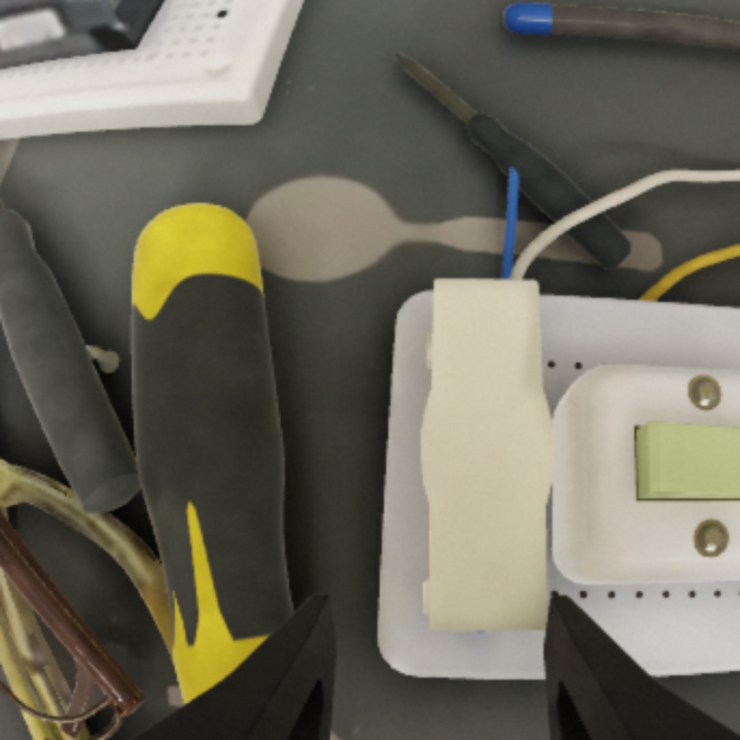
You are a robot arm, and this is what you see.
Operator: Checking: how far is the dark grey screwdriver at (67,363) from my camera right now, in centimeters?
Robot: 16.8 centimeters
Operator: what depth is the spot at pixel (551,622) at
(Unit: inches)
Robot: 3.9 inches
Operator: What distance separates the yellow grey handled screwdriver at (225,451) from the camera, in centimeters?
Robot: 14.0 centimeters
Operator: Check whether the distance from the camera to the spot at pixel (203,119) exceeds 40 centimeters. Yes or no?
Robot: no
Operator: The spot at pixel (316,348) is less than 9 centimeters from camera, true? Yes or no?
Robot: no
